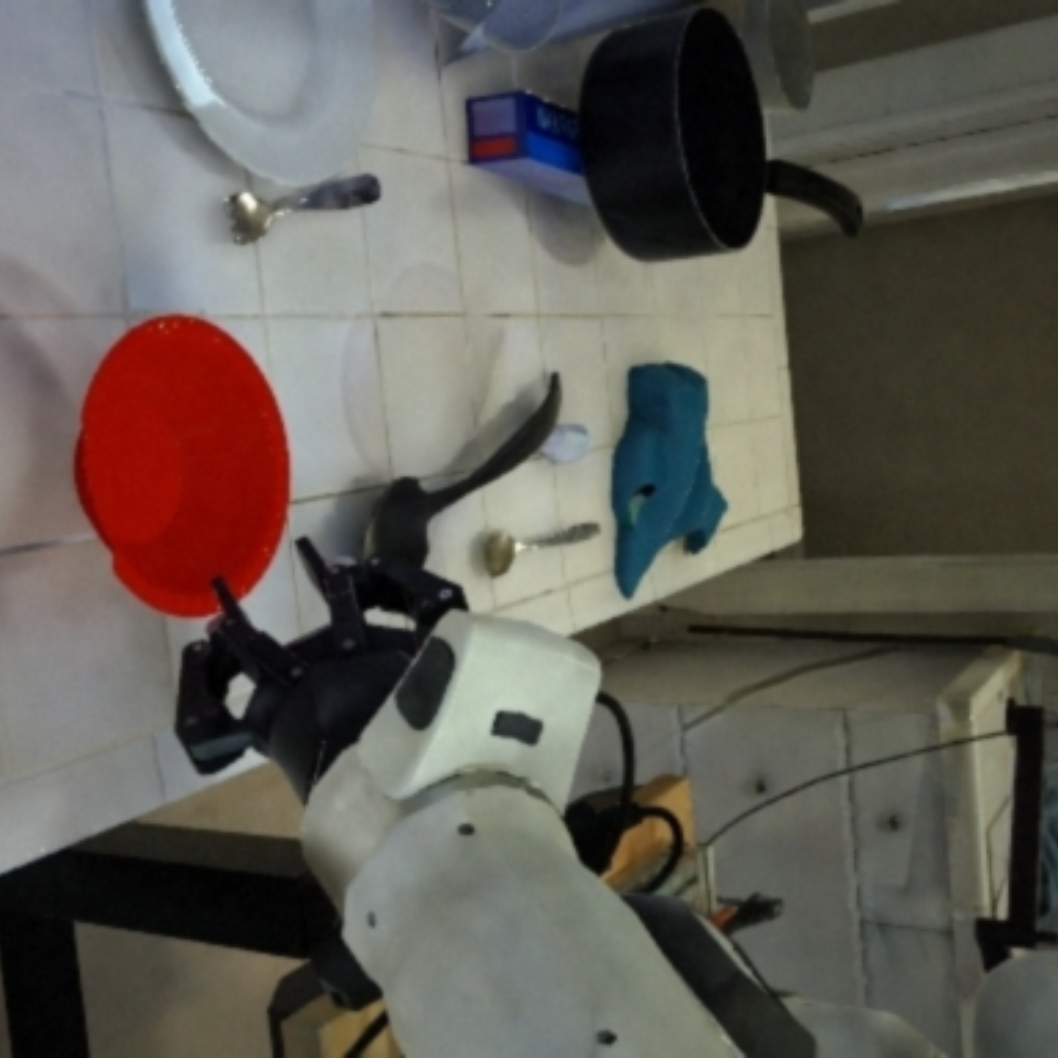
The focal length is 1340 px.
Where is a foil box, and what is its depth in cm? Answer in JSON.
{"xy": [530, 119], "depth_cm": 95.7}
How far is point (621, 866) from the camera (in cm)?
121.0
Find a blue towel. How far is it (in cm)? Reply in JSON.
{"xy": [662, 444], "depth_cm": 115.3}
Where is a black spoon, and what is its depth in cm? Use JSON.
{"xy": [398, 522], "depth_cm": 87.9}
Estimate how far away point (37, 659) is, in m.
0.643
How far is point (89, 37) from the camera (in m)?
0.687
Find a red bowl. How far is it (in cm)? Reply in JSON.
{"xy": [174, 494], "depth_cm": 72.0}
